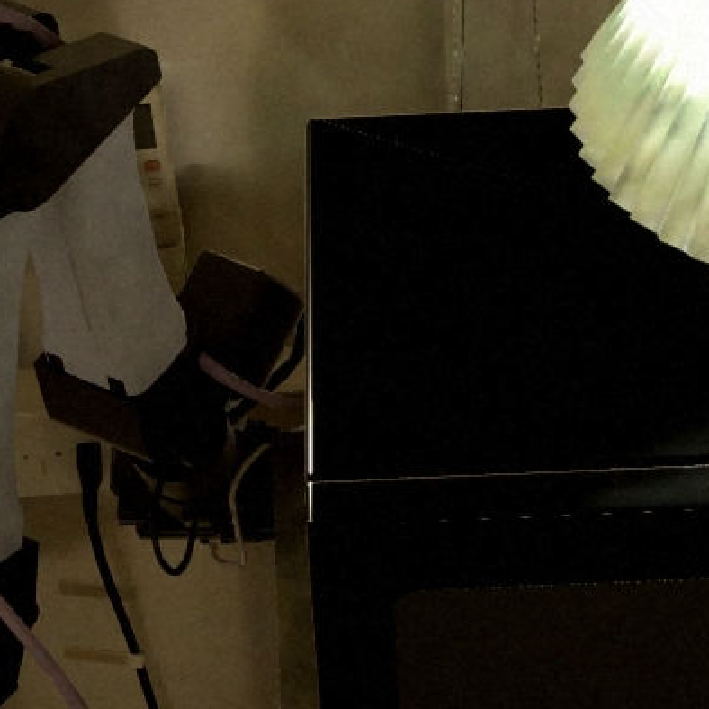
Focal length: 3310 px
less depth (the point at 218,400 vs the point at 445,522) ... point at 445,522
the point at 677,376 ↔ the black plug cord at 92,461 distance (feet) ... 2.1
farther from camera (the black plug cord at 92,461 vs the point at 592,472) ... black plug cord at 92,461
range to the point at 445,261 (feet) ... 4.9
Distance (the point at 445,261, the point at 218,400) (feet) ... 1.0
